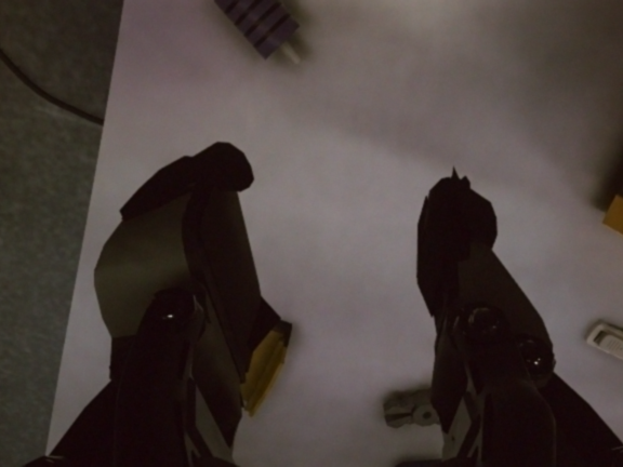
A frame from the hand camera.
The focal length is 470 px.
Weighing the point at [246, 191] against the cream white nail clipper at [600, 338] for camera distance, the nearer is the point at [246, 191].
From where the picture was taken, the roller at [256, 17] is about 20 cm away.
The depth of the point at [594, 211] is 27 cm.
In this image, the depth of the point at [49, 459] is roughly 8 cm.
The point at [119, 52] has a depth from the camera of 22 cm.
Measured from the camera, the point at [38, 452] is 113 cm away.
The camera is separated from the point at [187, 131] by 24 cm.
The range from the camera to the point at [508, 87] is 24 cm.
